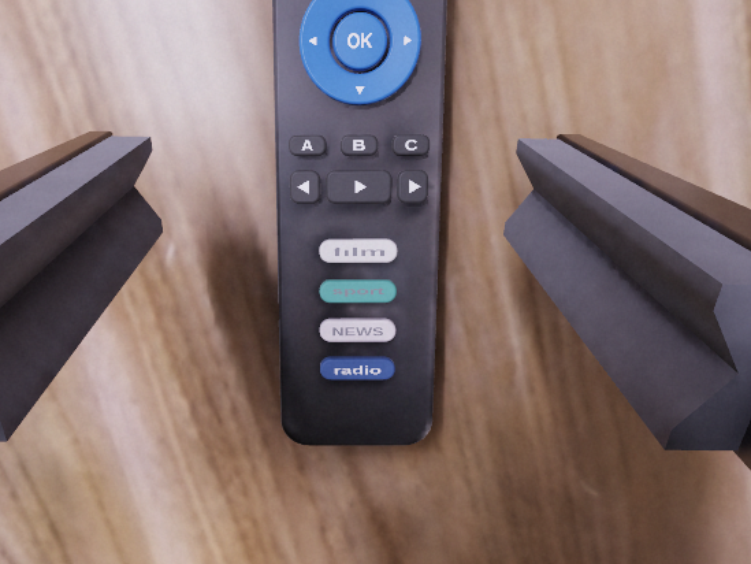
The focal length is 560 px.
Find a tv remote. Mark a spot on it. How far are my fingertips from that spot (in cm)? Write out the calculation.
Where the fingertips would meet: pixel (333, 172), depth ≈ 11.8 cm
Tv remote: pixel (376, 351), depth ≈ 13.7 cm
Forward = object depth - fingertip depth = 13.7 - 11.8 = 1.9 cm
Right of the fingertips ≈ 1.1 cm
Down from the fingertips ≈ 4.0 cm
Total distance = √(forward² + right² + down²) = √(1.9² + 1.1² + 4.0²) = 4.6 cm
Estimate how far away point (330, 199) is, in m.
0.128
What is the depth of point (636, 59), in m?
0.141
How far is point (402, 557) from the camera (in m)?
0.168
